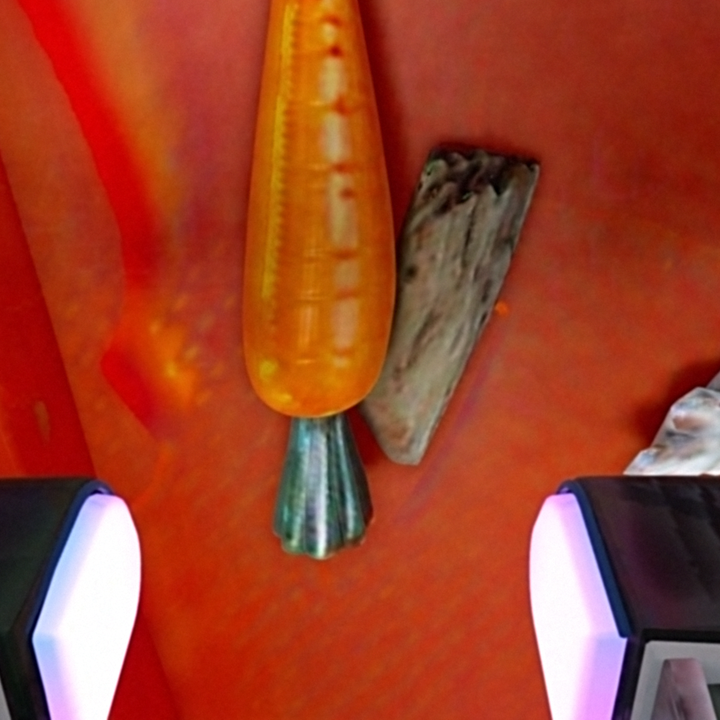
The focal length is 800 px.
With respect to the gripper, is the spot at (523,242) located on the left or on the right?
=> Right.
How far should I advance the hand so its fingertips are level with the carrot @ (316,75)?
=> About 5 cm.
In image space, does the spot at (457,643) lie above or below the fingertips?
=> Below.
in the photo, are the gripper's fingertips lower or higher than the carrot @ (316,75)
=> Lower.
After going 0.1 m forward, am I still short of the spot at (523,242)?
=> Nope.
